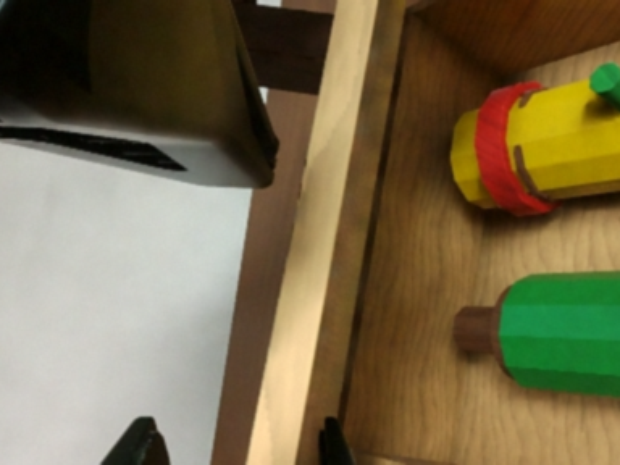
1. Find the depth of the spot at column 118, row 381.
40.4 centimetres
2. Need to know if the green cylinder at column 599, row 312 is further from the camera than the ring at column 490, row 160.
no
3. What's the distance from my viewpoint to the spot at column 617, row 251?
25.3 centimetres
